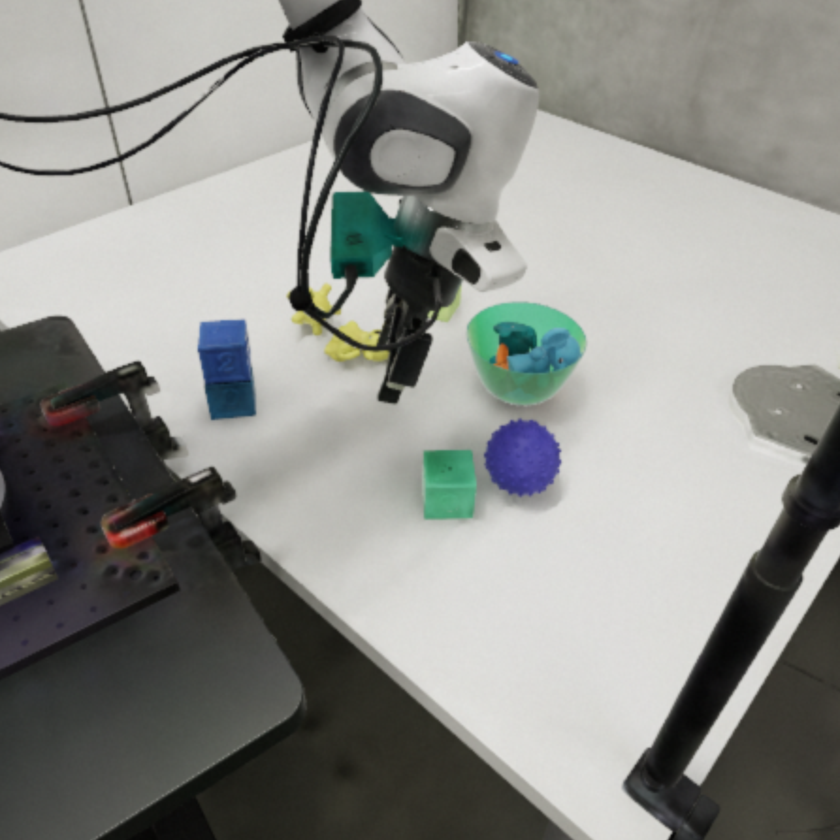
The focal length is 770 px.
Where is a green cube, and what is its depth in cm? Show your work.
Location: (441, 469)
Edge pixels: (449, 450), (449, 519)
Apparent span = 519 - 450 = 69 px
Real span ~ 7.4 cm
Depth = focal length * real span / apparent span = 770 * 7.4 / 69 = 82.6 cm
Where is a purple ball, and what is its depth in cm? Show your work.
Location: (522, 449)
Edge pixels: (508, 423), (539, 493)
Apparent span = sqrt((539 - 508)**2 + (493 - 423)**2) = 77 px
Real span ~ 8.2 cm
Depth = focal length * real span / apparent span = 770 * 8.2 / 77 = 82.0 cm
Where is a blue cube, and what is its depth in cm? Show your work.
Location: (228, 341)
Edge pixels: (222, 320), (226, 381)
Apparent span = sqrt((226 - 222)**2 + (381 - 320)**2) = 61 px
Real span ~ 7.3 cm
Depth = focal length * real span / apparent span = 770 * 7.3 / 61 = 92.1 cm
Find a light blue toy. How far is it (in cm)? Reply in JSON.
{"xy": [543, 356], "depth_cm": 90.0}
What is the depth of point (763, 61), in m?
1.395
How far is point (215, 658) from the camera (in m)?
0.589
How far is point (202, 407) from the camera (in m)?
0.956
